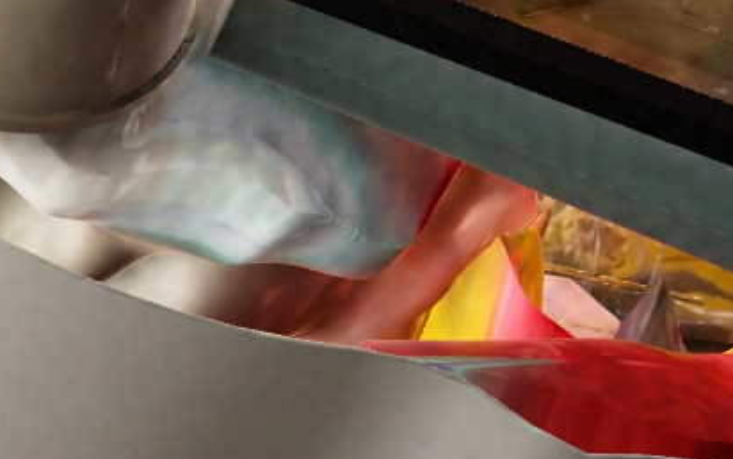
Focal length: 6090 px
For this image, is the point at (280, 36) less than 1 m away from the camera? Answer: no
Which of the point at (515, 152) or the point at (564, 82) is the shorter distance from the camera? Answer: point at (564, 82)
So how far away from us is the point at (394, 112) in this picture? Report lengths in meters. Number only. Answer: 1.93
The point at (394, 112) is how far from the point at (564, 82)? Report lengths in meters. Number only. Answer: 0.32
